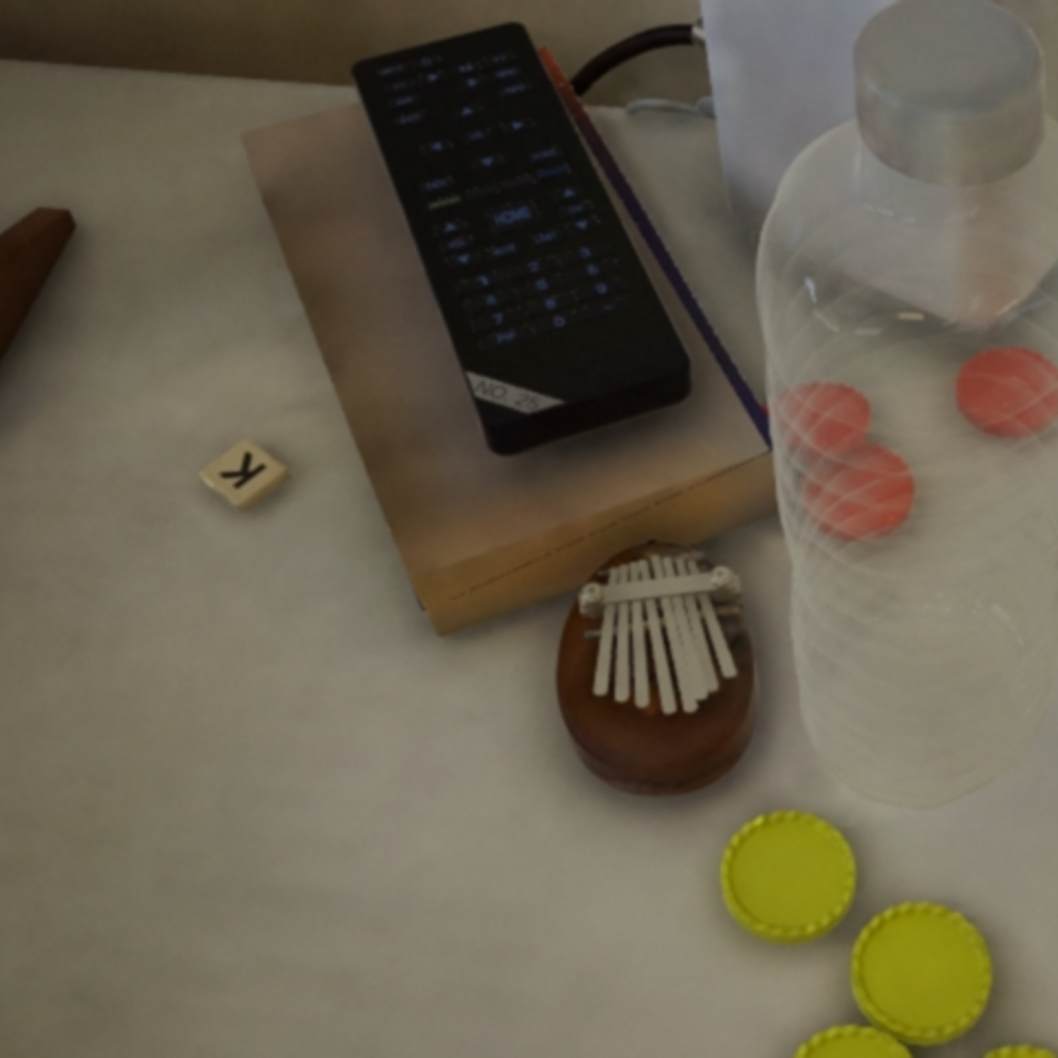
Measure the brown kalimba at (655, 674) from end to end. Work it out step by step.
Actual size ≈ 6.7 cm
Opposite edges: (634, 546), (675, 795)
Apparent size = sqrt((675 - 634)^2 + (795 - 546)^2) = 252 px
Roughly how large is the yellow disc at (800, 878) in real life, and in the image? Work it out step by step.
Actual size ≈ 3.1 cm
Opposite edges: (720, 878), (855, 878)
Apparent size = 855 - 720 = 135 px
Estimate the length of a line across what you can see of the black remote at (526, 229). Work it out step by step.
Actual size ≈ 5.6 cm
Opposite edges: (421, 269), (610, 199)
Apparent size = sqrt((610 - 421)^2 + (269 - 199)^2) = 202 px
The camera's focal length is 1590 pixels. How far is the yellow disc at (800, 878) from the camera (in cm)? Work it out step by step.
Distance from the camera = focal length * actual size / apparent size = 1590 * 3.1 / 135 = 36.5 cm
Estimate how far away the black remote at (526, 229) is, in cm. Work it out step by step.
Distance from the camera = focal length * actual size / apparent size = 1590 * 5.6 / 202 = 44.1 cm
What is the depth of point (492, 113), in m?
0.466
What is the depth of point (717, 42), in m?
0.436
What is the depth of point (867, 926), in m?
0.360
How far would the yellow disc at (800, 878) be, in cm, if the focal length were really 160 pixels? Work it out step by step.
Distance from the camera = focal length * actual size / apparent size = 160 * 3.1 / 135 = 3.7 cm
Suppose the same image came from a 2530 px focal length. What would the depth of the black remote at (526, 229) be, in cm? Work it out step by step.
Distance from the camera = focal length * actual size / apparent size = 2530 * 5.6 / 202 = 70.1 cm
